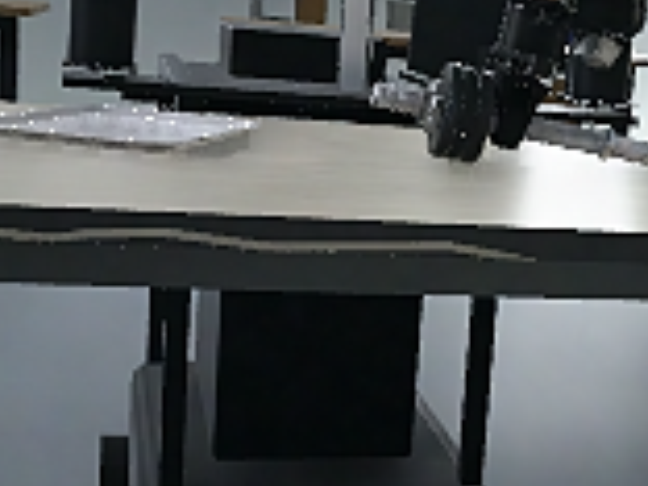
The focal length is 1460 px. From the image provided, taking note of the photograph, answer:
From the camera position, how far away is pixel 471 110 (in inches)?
54.45

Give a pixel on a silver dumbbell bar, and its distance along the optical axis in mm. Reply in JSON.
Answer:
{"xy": [546, 135], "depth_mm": 1427}

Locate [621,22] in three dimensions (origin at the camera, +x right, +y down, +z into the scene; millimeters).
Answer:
(364, -274, 1783)

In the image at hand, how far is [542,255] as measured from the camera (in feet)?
3.562

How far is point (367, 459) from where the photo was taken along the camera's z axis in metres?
2.099

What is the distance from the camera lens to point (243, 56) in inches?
86.84

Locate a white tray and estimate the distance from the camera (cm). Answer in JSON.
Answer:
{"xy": [43, 118], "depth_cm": 150.3}

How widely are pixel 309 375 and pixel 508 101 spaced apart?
29.40 inches

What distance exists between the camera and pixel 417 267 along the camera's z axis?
1126 millimetres

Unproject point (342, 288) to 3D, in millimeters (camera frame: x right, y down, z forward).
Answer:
(15, 35, 1121)

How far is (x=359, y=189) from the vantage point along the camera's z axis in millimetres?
1216

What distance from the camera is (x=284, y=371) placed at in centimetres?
205.3

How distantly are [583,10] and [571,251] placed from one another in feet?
2.536

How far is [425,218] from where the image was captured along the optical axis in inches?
42.87
